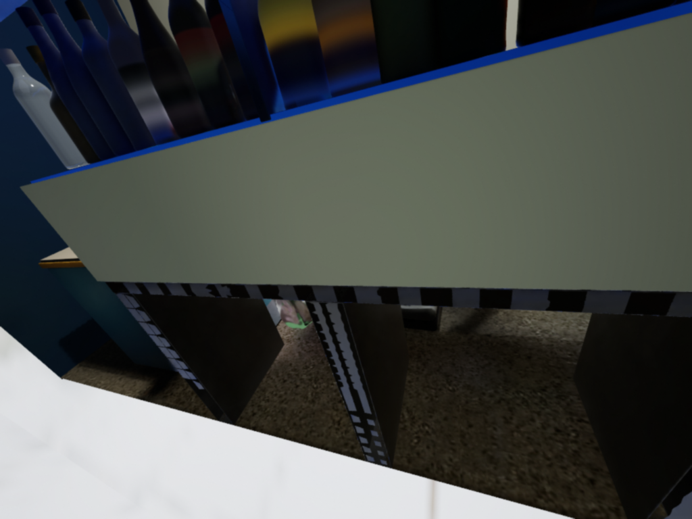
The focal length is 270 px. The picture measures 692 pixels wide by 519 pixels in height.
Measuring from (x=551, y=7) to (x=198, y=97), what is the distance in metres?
0.610

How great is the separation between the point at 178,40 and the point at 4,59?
590 mm

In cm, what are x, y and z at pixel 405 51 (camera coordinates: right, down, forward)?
(8.5, -29.8, 39.2)

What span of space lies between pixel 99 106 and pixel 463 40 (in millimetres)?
796

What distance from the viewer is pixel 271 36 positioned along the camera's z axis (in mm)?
439

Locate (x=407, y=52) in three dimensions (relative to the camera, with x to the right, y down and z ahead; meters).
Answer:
(0.089, -0.297, 0.392)

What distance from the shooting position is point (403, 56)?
39.5 centimetres

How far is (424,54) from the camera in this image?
39.4 cm

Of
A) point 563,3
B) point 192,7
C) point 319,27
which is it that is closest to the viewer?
point 563,3

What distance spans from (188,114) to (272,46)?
24.5 cm

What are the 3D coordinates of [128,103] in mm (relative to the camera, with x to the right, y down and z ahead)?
(-502, -360, 632)

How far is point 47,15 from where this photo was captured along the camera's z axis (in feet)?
1.899

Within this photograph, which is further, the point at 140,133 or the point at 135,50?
the point at 140,133

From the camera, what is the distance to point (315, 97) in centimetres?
47.4

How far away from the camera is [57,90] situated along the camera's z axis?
65.4 centimetres

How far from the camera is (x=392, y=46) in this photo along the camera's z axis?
1.296ft

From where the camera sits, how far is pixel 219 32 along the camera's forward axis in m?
0.477

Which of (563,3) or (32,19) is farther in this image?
(32,19)

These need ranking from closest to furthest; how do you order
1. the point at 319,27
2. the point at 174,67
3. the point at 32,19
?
the point at 319,27 < the point at 174,67 < the point at 32,19

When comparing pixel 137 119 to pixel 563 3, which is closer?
pixel 563 3

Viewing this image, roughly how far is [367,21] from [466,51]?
0.503 feet

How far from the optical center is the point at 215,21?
0.471 meters

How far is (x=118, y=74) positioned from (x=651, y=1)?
910 mm
